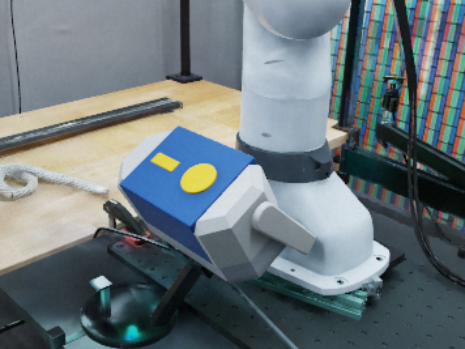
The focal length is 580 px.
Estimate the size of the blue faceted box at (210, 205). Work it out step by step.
True size ≈ 19.0 cm
Edges: (156, 134), (262, 273)
Apparent size = √((262 - 156)² + (273 - 134)²) = 175 px
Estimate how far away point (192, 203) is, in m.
0.555
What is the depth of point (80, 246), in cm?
84.1
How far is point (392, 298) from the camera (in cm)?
71.4
